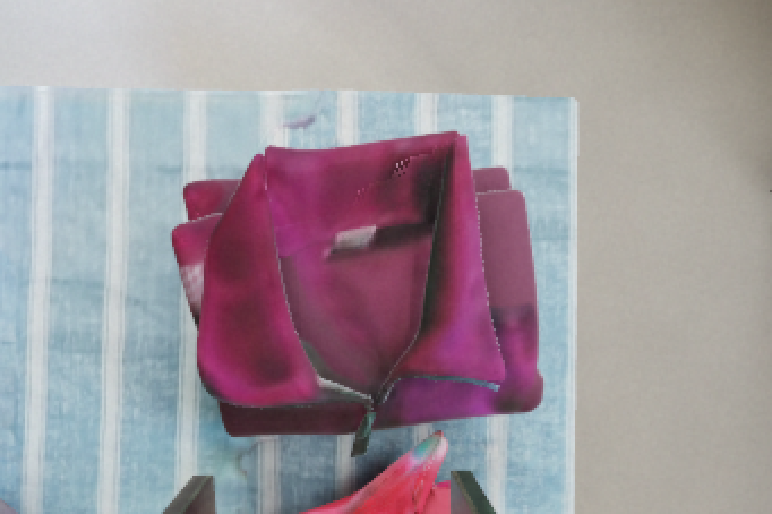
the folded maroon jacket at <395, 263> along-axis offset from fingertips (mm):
147
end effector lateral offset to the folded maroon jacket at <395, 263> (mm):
35 right
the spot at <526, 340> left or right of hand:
right
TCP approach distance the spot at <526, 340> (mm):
151
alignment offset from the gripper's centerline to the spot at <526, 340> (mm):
129 right and 30 up
